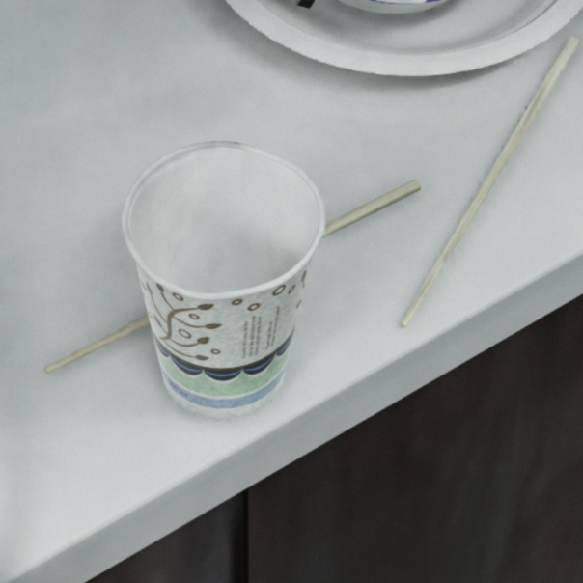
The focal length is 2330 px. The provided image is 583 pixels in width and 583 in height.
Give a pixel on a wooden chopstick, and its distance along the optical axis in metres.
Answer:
(470, 213), 1.191 metres

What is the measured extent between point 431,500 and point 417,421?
0.093 meters

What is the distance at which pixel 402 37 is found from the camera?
1.271 m

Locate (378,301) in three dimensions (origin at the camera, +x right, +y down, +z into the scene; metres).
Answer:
(0.044, 0.005, 1.161)

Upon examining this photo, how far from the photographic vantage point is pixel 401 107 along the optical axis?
1242 millimetres

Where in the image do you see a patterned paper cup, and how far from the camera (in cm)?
[245,269], 112.2 cm

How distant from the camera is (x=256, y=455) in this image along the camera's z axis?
1.119 metres

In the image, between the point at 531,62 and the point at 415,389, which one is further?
the point at 531,62

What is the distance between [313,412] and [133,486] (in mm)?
97

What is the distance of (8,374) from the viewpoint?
1130mm

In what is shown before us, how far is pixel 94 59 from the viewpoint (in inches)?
49.66

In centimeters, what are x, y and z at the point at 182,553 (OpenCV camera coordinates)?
(-5.5, 13.3, 118.5)

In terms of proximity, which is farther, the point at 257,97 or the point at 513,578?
the point at 513,578

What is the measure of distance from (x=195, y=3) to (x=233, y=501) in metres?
0.288

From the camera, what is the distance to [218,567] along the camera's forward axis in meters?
1.219

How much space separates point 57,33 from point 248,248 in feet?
0.750

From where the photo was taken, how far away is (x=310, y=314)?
115.5 centimetres

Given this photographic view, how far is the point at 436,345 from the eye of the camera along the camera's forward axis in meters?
1.155

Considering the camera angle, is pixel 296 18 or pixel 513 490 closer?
pixel 296 18
